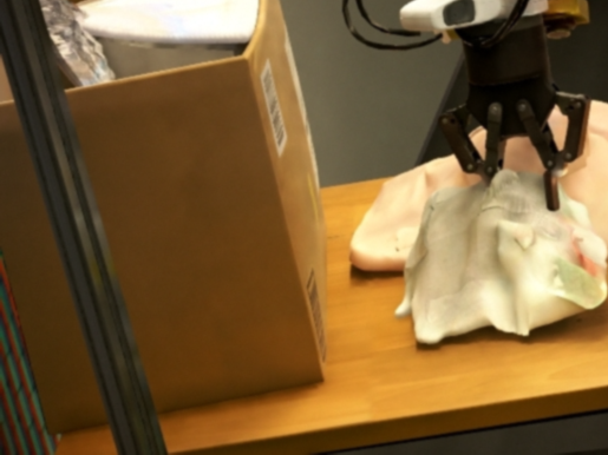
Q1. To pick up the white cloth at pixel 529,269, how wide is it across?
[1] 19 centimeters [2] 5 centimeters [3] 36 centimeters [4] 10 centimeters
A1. [1]

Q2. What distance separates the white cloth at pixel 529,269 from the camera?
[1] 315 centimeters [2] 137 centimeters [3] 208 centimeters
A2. [1]

